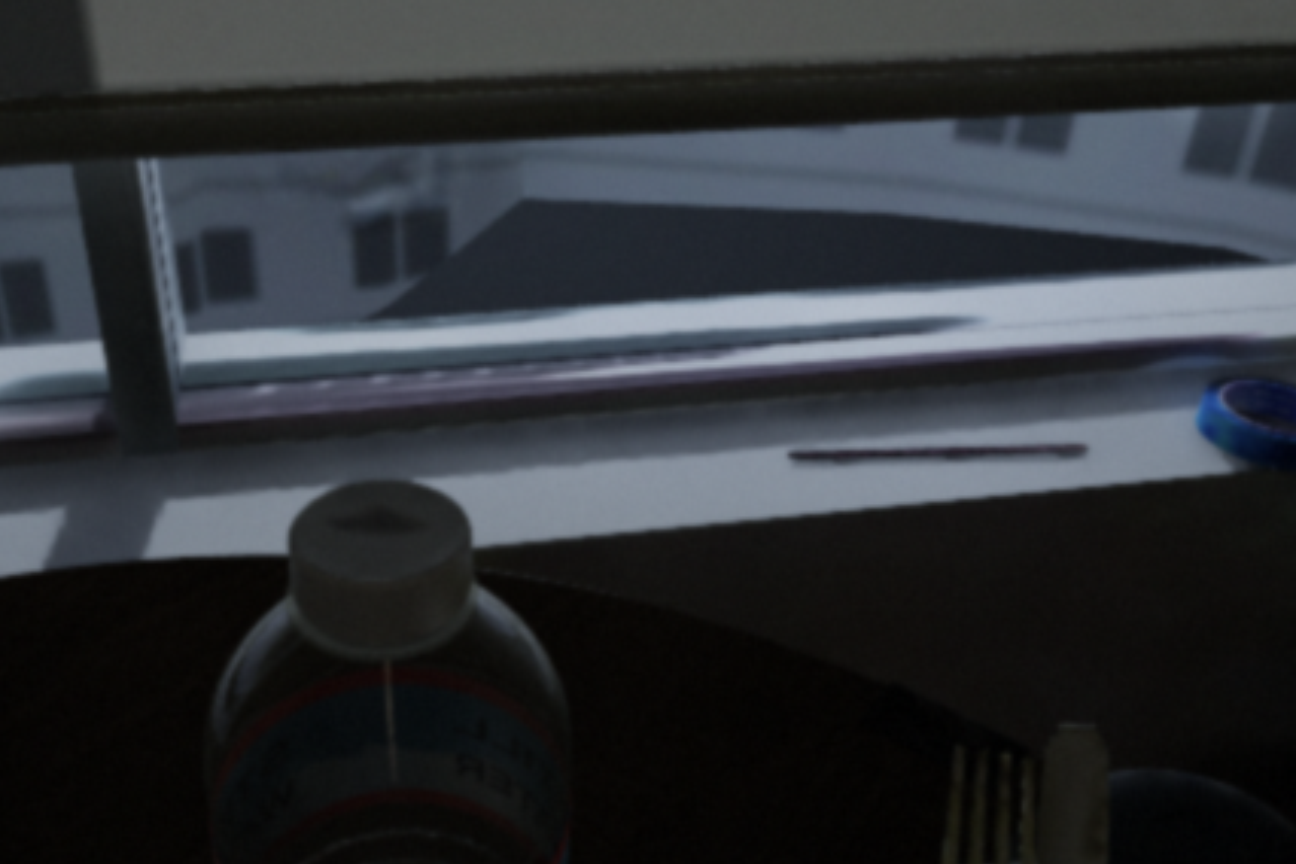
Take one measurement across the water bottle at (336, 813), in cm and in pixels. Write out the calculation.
True size ≈ 5.9 cm
Edges: (209, 813), (568, 813)
Apparent size = 568 − 209 = 359 px
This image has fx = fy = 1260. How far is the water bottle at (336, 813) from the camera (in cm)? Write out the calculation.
Depth = focal length × true size / apparent size = 1260 × 5.9 / 359 = 20.7 cm
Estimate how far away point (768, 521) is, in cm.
86.4
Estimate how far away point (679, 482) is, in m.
0.901
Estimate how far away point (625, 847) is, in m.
0.387
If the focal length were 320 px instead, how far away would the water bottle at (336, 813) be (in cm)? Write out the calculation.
Depth = focal length × true size / apparent size = 320 × 5.9 / 359 = 5.3 cm
